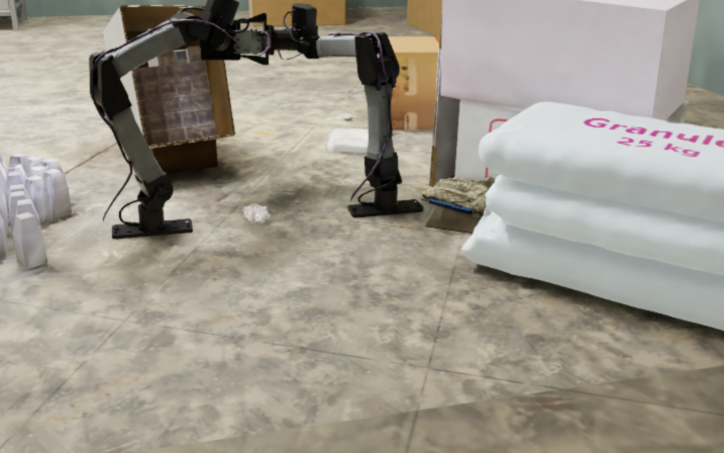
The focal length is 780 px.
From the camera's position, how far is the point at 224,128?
2.386m

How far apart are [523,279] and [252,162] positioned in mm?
1050

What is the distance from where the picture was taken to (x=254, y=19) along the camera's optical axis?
2137mm

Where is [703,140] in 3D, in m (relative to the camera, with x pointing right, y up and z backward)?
(0.726, 0.184, -1.690)

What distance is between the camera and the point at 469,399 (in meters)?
1.366

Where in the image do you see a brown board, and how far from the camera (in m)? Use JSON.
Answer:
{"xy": [453, 217], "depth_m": 2.092}

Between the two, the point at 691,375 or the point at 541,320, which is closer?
the point at 691,375

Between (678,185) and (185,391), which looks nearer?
(185,391)

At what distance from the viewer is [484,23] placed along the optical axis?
2021 millimetres

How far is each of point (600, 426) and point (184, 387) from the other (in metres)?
0.710

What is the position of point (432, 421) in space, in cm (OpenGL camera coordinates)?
(11.7, -32.3, -131.1)

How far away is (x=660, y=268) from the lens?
1.603m

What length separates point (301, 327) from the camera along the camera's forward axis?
157.3 cm

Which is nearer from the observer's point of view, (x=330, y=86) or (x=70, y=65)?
(x=330, y=86)

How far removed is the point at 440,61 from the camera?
2.151 m

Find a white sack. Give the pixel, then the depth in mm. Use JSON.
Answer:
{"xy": [635, 158], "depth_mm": 1580}

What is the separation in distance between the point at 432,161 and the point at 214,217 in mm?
656

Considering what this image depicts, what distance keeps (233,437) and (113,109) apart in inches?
34.36

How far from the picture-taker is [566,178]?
5.345 feet
